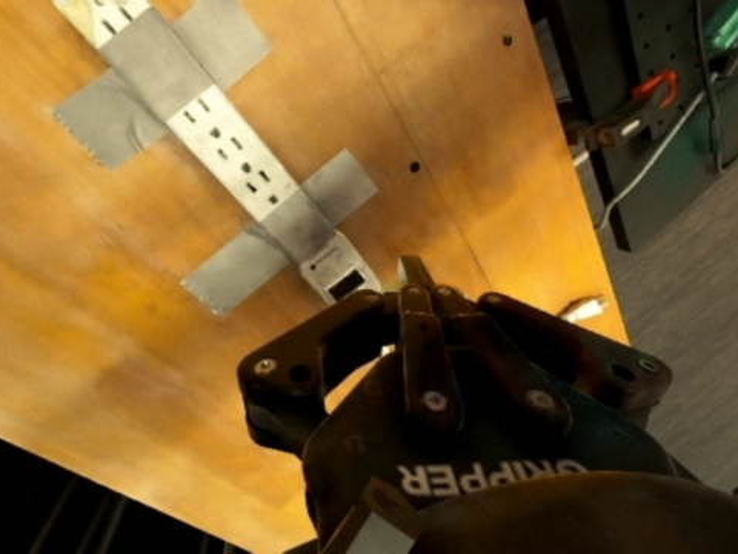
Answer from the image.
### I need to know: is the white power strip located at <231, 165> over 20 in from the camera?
nope

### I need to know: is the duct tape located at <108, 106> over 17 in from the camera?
nope

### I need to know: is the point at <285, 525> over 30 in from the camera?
nope

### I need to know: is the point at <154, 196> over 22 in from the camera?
nope

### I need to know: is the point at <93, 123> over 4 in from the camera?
yep

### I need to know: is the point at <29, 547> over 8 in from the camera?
yep

